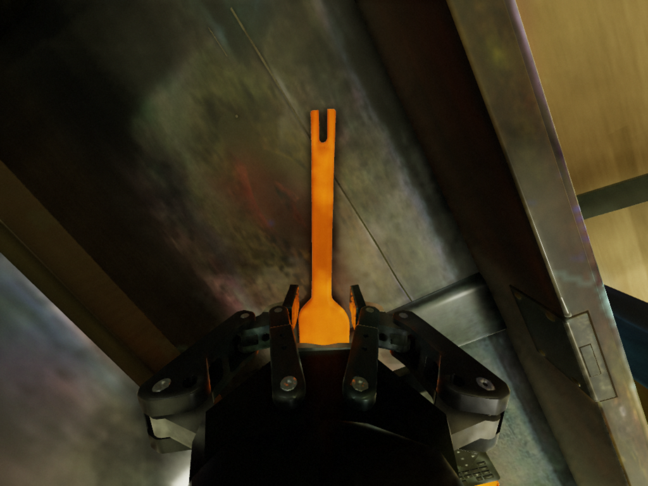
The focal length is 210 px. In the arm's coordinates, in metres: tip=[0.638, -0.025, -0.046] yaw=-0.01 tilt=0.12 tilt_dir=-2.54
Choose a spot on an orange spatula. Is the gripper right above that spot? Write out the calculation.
Orange spatula: at (315, 324)
Going straight down, the gripper lands at: (327, 278)
Offset right in the picture ≈ -0.012 m
Offset up in the picture ≈ -0.055 m
Picture right, in the arm's axes = (cos(yaw), sin(yaw)) = (cos(-0.01), sin(-0.01)) = (1.000, -0.010)
Picture up, in the arm's axes = (-sin(yaw), cos(yaw)) = (0.010, 1.000)
Move = offset right * picture right + offset up * picture up = -0.012 * (1.000, -0.010) + (-0.055) * (0.010, 1.000) = (-0.013, -0.055) m
Goal = tip + move = (0.638, -0.025) + (-0.013, -0.055) = (0.625, -0.080) m
Distance to move = sqrt((-0.013)^2 + (-0.055)^2) = 0.057 m
Lined up (within 0.02 m)? 0.057 >= 0.02, so no
